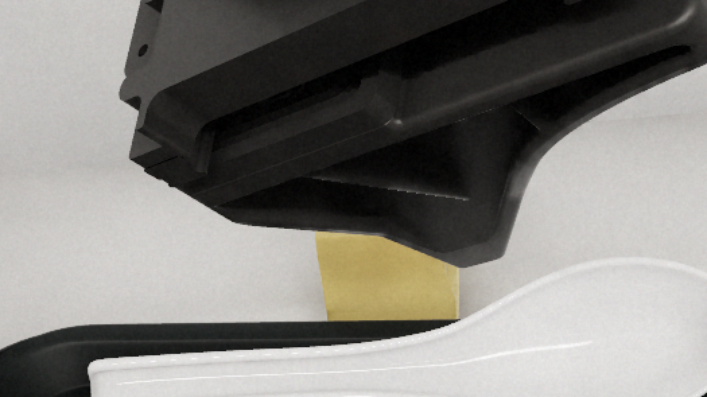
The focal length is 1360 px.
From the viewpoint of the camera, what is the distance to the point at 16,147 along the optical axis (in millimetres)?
437

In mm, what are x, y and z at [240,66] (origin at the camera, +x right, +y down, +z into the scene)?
(-17, -20, 207)

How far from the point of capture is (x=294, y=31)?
0.197 metres

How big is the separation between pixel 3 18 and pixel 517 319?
0.607ft

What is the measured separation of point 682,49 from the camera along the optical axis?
18.8 cm

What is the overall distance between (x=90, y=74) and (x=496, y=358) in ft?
0.545

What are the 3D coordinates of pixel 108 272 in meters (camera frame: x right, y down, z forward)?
(-0.071, 0.021, 0.395)

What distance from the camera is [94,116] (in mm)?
431

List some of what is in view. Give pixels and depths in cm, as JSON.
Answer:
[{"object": "white spoon", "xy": [636, 320], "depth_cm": 32.2}]

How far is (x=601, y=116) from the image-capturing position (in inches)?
17.19

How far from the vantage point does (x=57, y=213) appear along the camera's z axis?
1.386 ft

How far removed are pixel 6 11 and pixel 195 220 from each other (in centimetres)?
8.3

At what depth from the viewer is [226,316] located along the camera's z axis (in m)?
0.373

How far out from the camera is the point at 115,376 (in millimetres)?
332

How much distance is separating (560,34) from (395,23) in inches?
0.94
